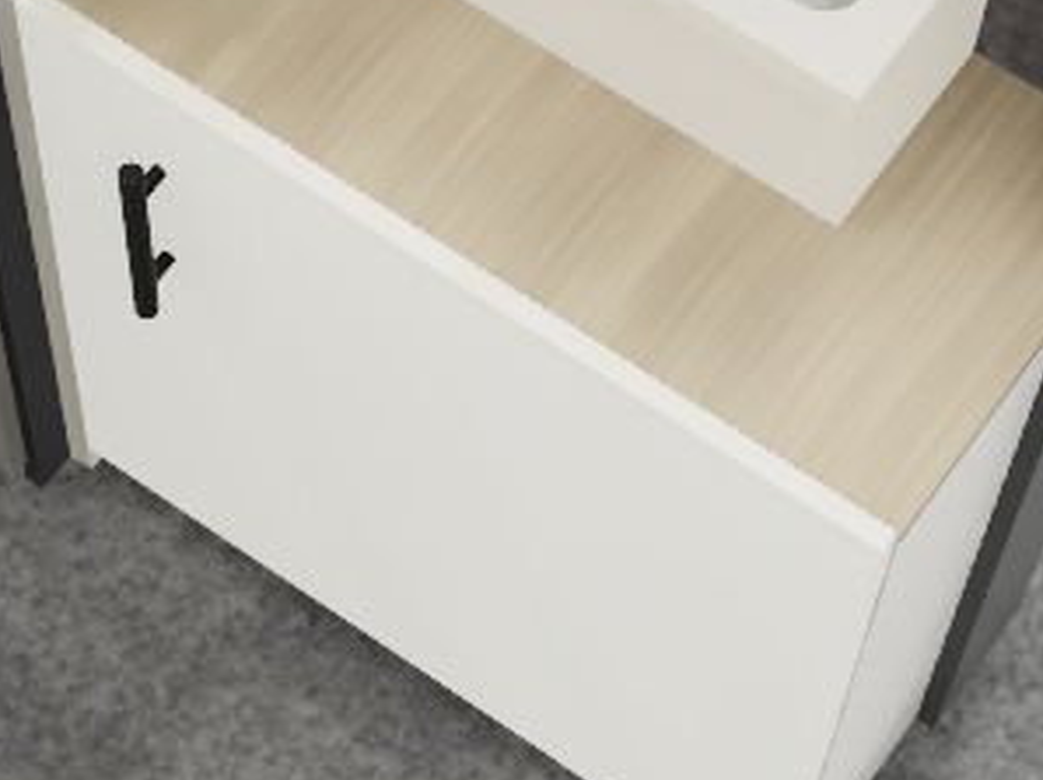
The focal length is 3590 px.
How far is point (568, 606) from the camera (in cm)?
173.5
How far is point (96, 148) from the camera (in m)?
1.653
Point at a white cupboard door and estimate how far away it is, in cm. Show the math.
Position in the image: (677, 704)
Opposite edges: (49, 217), (836, 718)
Apparent size = sqrt((836 - 49)**2 + (718 - 217)**2) = 933 px
True size ~ 45.6 cm
Distance = focal length * true size / apparent size = 3590 * 45.6 / 933 = 175.5 cm
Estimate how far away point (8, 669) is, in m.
1.968
